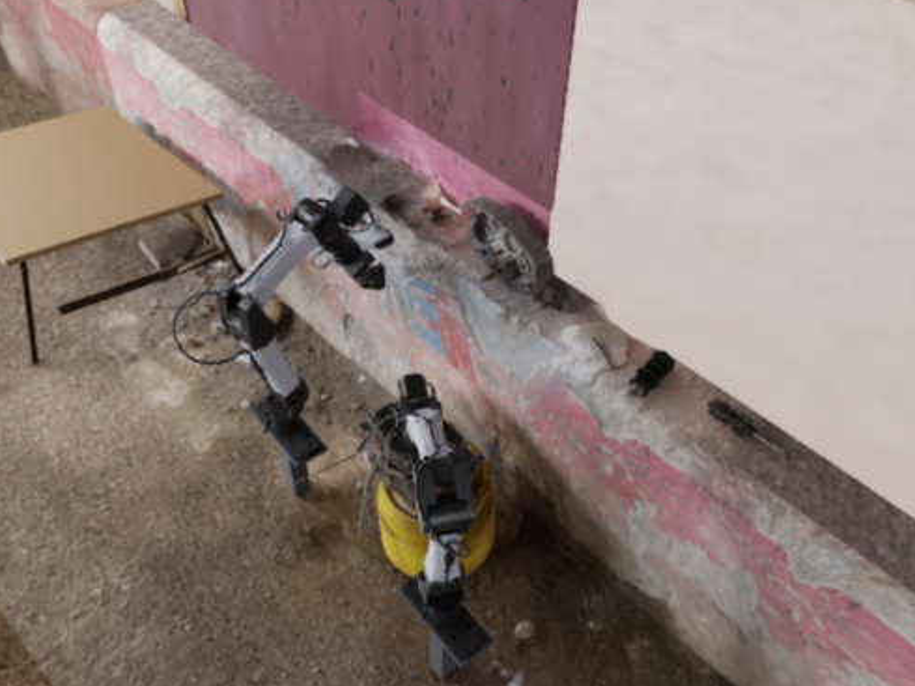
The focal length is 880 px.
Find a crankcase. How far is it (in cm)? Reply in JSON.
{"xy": [527, 264], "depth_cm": 189.7}
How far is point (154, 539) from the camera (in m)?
2.11
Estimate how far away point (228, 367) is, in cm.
250.5
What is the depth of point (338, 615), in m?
2.01
